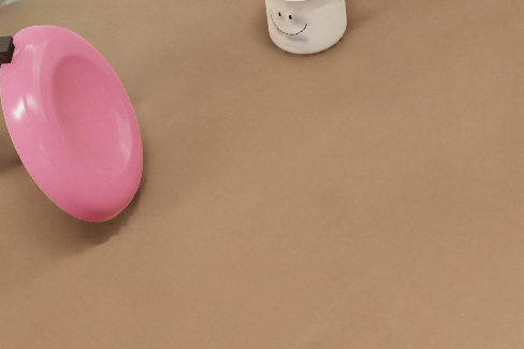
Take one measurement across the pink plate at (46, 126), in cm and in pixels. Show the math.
Physical span: about 19.2 cm
Opposite edges: (29, 26), (113, 216)
Apparent span = sqrt((113 - 29)^2 + (216 - 26)^2) = 208 px
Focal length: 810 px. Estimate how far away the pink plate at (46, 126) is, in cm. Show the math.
Distance = focal length * physical span / apparent span = 810 * 19.2 / 208 = 74.8 cm
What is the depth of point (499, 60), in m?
0.841
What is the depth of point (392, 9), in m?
0.916
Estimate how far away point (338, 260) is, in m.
0.742
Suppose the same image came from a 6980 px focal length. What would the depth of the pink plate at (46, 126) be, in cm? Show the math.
Distance = focal length * physical span / apparent span = 6980 * 19.2 / 208 = 644.3 cm
